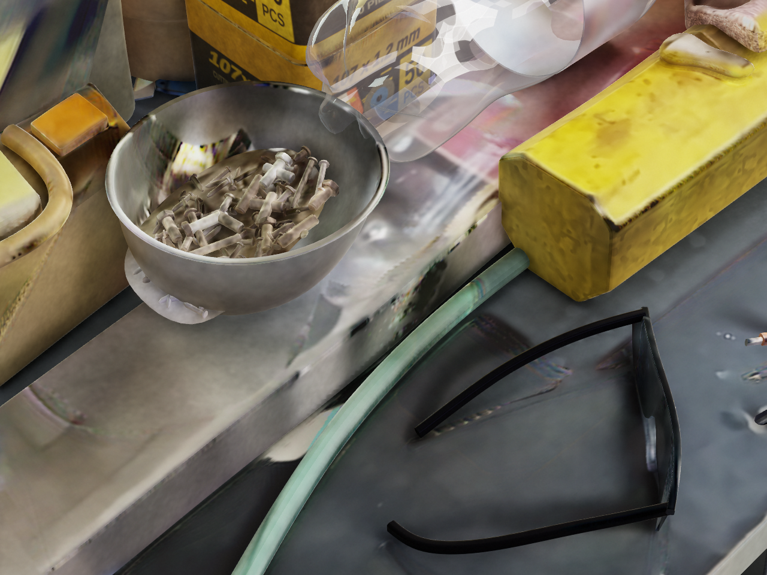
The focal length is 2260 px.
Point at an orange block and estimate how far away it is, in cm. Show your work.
Pixel: (54, 129)
Edge pixels: (43, 142), (95, 107)
Size in the image = sqrt((95 - 43)^2 + (142 - 107)^2) = 63 px
Physical size: about 3.9 cm
Distance from the camera = focal length * physical size / size in the image = 2260 * 3.9 / 63 = 139.9 cm
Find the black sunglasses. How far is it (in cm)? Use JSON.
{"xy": [645, 366], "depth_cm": 132.3}
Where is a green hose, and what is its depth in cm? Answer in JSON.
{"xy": [459, 309], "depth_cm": 136.5}
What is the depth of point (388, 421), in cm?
131.9
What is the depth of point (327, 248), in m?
1.27
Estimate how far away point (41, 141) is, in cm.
135.9
